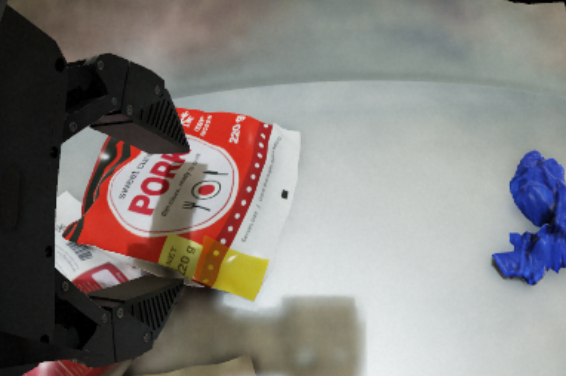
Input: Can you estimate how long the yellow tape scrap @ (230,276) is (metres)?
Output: The physical length of the yellow tape scrap @ (230,276) comes to roughly 0.041 metres.
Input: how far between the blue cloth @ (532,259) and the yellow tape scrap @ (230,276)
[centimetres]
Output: The distance separating the blue cloth @ (532,259) and the yellow tape scrap @ (230,276) is roughly 20.8 centimetres.
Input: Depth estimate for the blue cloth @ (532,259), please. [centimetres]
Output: Measured from the camera, the blue cloth @ (532,259) is 20.4 centimetres away.
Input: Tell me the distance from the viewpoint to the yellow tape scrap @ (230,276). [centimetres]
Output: From where the picture was taken, the yellow tape scrap @ (230,276) is about 20.5 centimetres away.
